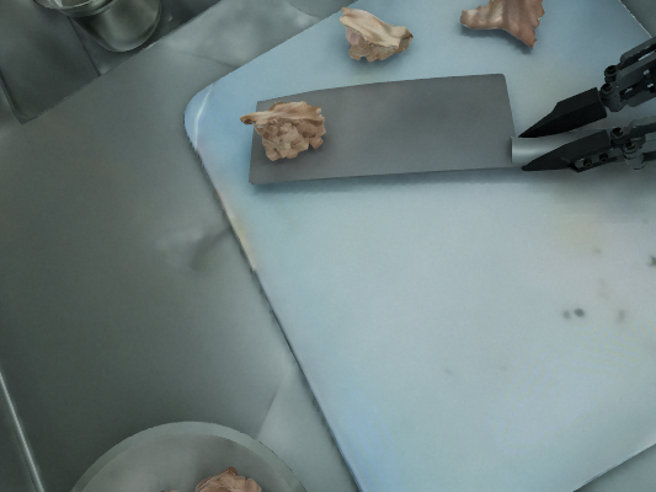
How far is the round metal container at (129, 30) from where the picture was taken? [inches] 35.1 inches
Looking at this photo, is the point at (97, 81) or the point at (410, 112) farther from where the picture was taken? the point at (97, 81)
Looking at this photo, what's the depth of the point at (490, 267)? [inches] 15.1 inches
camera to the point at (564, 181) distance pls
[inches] 15.4 inches
